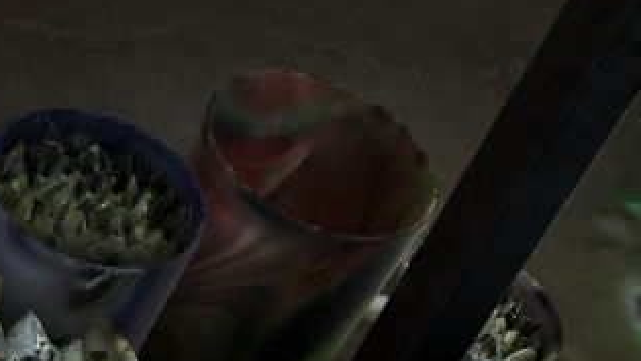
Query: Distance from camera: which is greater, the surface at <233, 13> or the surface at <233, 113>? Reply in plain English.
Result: Looks like the surface at <233, 13>.
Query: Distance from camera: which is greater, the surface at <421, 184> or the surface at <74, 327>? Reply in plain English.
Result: Looks like the surface at <421, 184>.
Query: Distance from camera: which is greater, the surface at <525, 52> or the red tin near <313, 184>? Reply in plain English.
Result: Looks like the surface at <525, 52>.
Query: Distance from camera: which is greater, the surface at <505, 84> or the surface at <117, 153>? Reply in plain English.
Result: Looks like the surface at <505, 84>.
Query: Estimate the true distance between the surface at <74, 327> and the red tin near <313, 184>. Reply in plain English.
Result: 29.1 cm or so.
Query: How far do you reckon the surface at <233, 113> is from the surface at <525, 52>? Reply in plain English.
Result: Close to 65.8 cm.
